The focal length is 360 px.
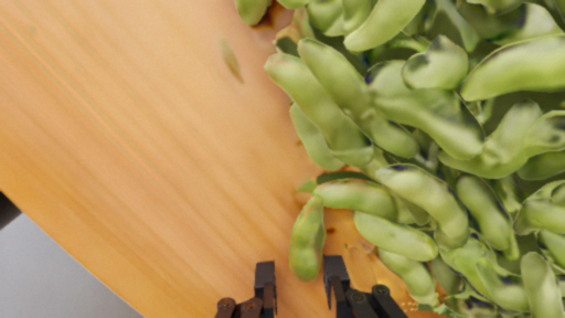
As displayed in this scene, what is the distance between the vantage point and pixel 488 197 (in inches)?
5.22

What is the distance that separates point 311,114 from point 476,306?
0.354 feet

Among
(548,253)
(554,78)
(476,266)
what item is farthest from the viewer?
(476,266)

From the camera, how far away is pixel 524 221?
0.401 feet

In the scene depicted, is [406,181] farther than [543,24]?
Yes

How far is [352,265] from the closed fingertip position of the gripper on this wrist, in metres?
0.03

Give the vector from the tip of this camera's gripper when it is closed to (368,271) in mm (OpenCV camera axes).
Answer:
(34, 3, 3)

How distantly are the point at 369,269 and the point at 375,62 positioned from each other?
4.01 inches

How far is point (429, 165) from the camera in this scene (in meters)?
0.14

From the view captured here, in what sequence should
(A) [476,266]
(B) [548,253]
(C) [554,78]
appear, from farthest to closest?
1. (A) [476,266]
2. (B) [548,253]
3. (C) [554,78]

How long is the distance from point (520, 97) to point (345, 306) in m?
0.10

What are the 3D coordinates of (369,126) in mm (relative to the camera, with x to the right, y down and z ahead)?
(30, -11, 124)

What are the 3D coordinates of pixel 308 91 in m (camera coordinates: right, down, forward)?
(0.009, -0.024, 0.127)

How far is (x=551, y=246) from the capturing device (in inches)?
4.82

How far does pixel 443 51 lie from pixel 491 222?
6.9 centimetres

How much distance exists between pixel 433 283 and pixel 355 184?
0.219 ft

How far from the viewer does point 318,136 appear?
14.4 cm

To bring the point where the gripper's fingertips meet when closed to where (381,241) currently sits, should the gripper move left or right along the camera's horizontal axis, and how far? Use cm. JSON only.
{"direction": "right", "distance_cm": 3.6}

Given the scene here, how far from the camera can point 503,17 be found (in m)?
0.10

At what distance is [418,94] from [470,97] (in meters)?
0.01

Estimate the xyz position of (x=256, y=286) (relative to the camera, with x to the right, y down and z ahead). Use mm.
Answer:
(-11, 54, 153)

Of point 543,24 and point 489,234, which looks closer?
point 543,24

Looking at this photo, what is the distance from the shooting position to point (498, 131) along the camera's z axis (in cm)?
11.1

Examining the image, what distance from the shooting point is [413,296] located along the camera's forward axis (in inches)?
6.89

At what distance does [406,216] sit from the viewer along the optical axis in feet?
0.51

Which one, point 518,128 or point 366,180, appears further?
point 366,180
